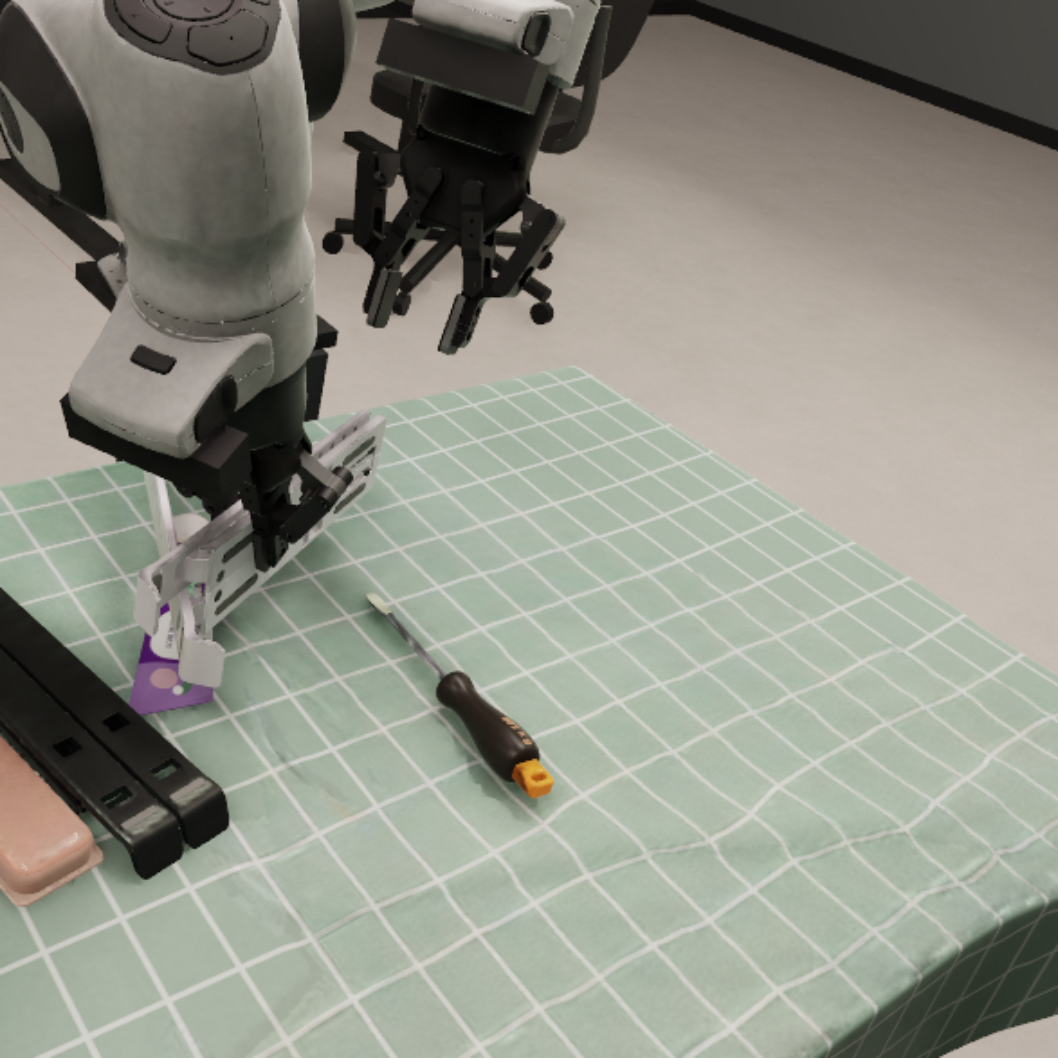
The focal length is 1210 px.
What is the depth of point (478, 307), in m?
0.749
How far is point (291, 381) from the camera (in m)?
0.598
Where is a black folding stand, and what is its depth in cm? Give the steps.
Location: (65, 741)
Endpoints: (12, 744), (87, 666)
Size in the image = √((87 - 12)² + (744 - 666)²) = 108 px
Physical size ≈ 6.3 cm
Distance from the camera = focal length · physical size / size in the image = 1210 · 6.3 / 108 = 70.6 cm
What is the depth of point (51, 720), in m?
0.668
